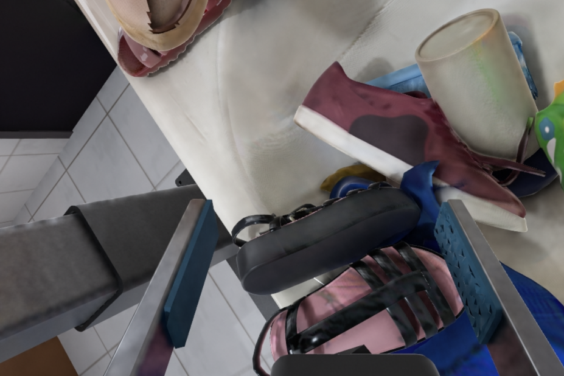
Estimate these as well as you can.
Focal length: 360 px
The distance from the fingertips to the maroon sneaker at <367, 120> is 0.220 m.
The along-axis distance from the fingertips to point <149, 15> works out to 0.113 m.
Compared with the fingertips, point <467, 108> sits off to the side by 0.131 m to the right.
